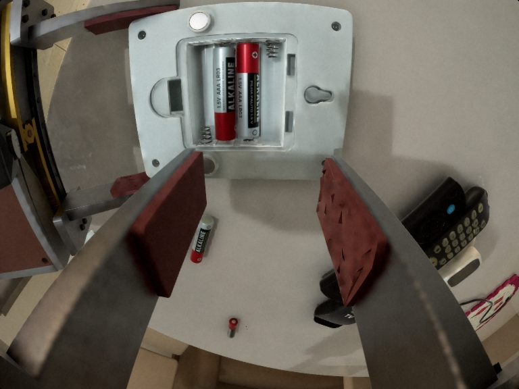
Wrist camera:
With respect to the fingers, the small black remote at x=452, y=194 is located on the right.
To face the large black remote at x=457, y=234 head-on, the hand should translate 166 millimetres right and 61 millimetres down.
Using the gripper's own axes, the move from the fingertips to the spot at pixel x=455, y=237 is 167 millimetres right, 65 millimetres down and 37 millimetres forward.
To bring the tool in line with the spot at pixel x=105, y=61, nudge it left.
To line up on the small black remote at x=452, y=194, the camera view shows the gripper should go down.
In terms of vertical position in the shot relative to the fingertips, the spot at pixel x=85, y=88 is further up.
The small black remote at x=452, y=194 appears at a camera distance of 118 millimetres.
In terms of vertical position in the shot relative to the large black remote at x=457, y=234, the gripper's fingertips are further up.
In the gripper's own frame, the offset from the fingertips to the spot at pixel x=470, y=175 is 177 millimetres right, 15 millimetres down and 57 millimetres forward.
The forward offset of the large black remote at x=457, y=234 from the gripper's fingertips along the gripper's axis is 37 millimetres.
